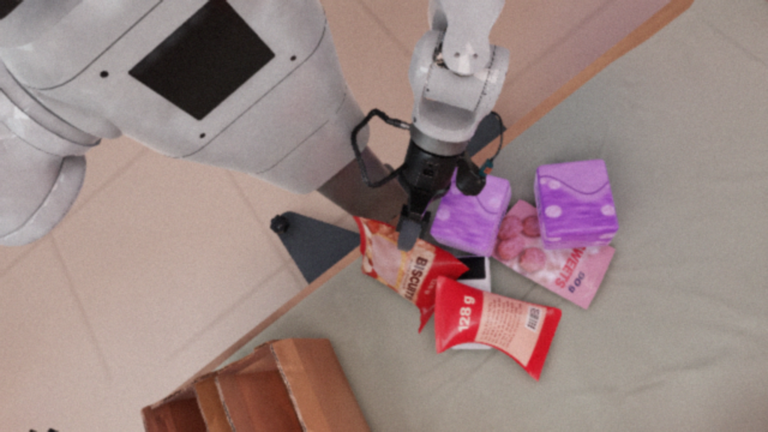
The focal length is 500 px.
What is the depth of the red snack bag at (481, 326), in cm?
75.2
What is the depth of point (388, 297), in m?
0.851
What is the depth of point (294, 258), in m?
1.663
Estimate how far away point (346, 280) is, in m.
0.881
